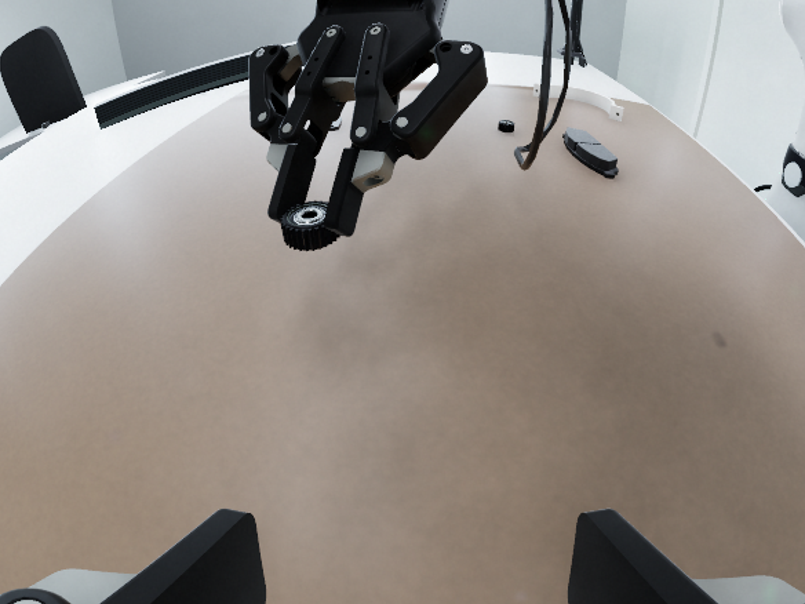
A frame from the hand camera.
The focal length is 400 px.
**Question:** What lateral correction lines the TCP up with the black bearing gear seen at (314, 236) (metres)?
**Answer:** Compared with the fingertips, the black bearing gear seen at (314, 236) sits off to the side by 0.048 m to the left.

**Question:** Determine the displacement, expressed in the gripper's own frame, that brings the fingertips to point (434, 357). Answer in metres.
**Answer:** In the gripper frame, the offset from the fingertips to point (434, 357) is 0.006 m to the right, 0.028 m up and 0.137 m forward.

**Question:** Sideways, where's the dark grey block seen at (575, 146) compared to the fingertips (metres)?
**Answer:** The sideways correction needed to align the end effector with the dark grey block seen at (575, 146) is 0.163 m to the right.

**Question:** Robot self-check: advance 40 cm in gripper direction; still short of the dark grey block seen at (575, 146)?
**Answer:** No.

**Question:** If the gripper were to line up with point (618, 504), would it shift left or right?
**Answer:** Relative to the end effector, point (618, 504) falls on the right.

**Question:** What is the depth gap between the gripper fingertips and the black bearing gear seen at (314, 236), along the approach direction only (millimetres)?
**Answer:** The axial distance from the jaws to the black bearing gear seen at (314, 236) is 105 mm.

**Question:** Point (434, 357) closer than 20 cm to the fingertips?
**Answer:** Yes.

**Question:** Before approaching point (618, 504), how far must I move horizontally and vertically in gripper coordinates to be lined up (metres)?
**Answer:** To line the gripper up with point (618, 504) in its own frame, it should move 0.081 m to the right and 0.033 m down.

